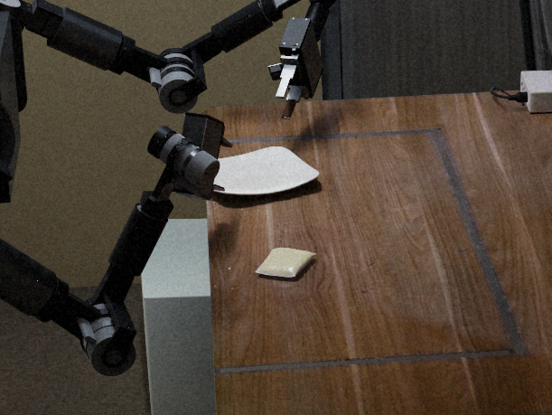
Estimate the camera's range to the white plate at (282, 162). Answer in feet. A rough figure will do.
15

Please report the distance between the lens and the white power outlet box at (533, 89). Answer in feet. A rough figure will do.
15

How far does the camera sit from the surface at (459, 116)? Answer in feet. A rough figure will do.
15

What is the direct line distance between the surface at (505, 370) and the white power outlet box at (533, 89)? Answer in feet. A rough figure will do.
4

